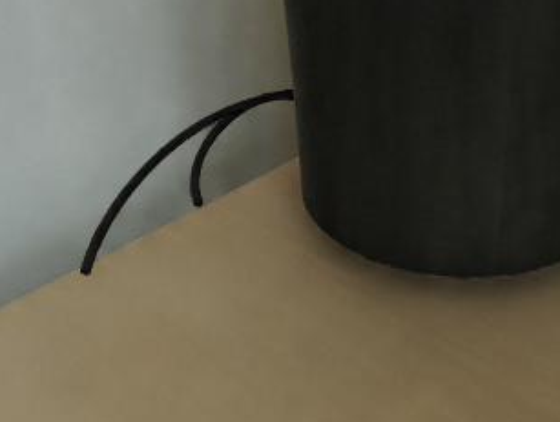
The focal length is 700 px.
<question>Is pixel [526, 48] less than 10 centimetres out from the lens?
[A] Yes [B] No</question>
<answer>B</answer>
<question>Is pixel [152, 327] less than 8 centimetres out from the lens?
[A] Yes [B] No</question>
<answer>B</answer>
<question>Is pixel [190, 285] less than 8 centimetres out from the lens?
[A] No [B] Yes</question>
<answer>A</answer>
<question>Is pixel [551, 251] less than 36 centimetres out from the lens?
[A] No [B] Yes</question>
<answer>B</answer>
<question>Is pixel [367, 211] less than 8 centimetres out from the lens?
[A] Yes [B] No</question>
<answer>B</answer>
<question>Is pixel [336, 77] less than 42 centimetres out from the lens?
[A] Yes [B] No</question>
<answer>A</answer>
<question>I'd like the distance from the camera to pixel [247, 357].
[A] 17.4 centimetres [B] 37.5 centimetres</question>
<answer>A</answer>
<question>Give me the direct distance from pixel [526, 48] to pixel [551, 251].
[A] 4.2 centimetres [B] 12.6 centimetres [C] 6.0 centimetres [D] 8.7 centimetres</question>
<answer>C</answer>
